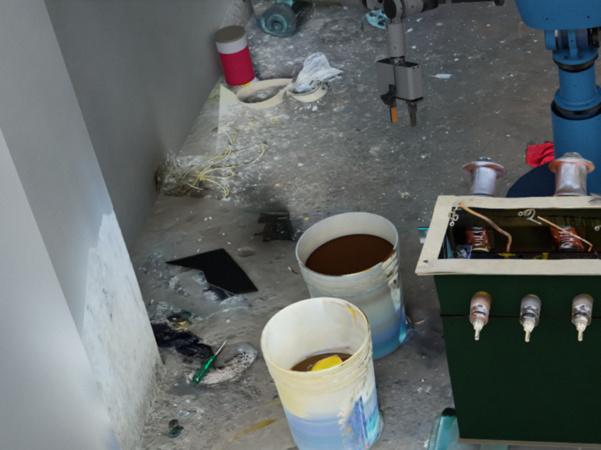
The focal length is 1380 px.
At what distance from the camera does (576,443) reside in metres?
3.67

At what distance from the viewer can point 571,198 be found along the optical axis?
354.5 centimetres

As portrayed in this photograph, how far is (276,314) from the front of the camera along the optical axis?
3.84m

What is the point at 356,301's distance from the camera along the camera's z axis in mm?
3999

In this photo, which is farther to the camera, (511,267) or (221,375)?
(221,375)

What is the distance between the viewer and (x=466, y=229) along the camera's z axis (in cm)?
365.5

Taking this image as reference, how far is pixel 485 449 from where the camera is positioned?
3.72 meters

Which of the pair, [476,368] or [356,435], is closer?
[476,368]

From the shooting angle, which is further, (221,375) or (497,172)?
(221,375)

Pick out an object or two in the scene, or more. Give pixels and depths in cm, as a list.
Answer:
- black sheet (226,266): 465.2 cm
- black cloth (182,346): 434.9 cm
- crumpled whitish scrap (316,71): 543.3 cm

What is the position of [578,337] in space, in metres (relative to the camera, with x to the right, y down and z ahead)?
(0.657, 0.267, 3.250)

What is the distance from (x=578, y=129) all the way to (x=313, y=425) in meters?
1.11

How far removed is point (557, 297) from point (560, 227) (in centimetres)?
27.8

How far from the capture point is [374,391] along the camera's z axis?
3.83 m

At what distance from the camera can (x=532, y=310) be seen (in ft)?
10.96

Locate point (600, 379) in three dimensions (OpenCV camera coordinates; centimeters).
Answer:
(76.3, 39.5, 351.0)

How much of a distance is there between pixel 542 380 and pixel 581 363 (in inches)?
4.80

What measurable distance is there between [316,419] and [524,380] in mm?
581
